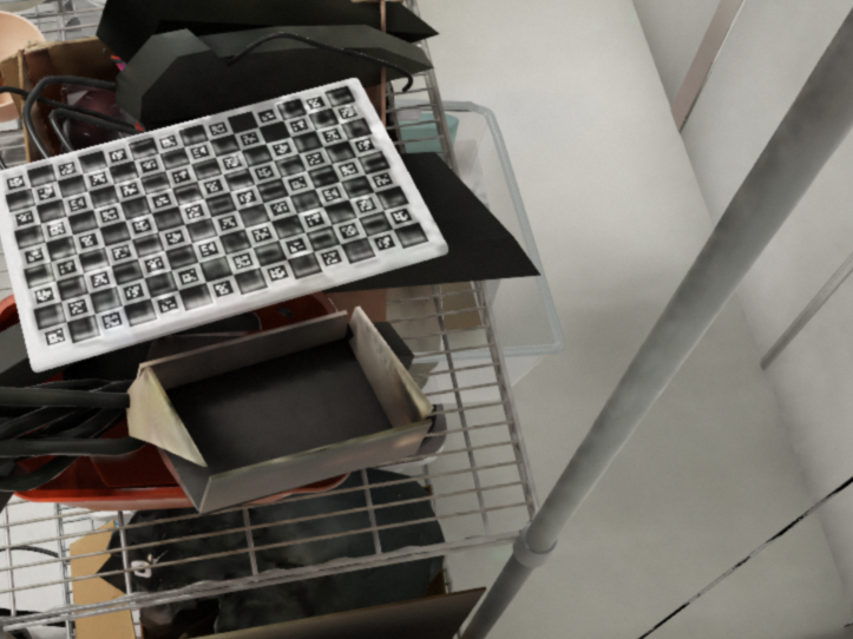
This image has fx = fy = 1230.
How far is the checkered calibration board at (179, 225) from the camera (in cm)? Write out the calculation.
True span ~ 29.5 cm
Endpoints: (9, 274), (402, 162)
Span in the image = sqrt((402 - 9)**2 + (274 - 162)**2) = 409 px
Distance from the camera = focal length * true span / span in the image = 1230 * 29.5 / 409 = 88.7 cm
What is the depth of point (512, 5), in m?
2.24
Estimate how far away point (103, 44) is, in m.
1.06
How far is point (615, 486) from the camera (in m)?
1.91
